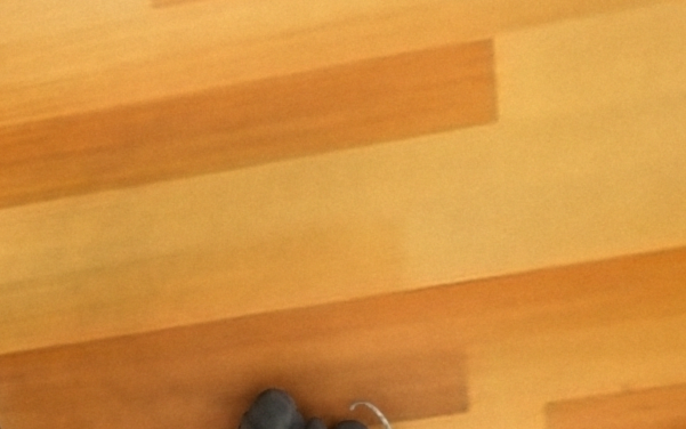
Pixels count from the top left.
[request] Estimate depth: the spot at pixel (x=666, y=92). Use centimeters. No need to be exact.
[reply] ~25 cm
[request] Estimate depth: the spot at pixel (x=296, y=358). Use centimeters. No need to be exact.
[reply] ~26 cm
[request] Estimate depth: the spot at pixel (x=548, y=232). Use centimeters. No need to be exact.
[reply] ~26 cm
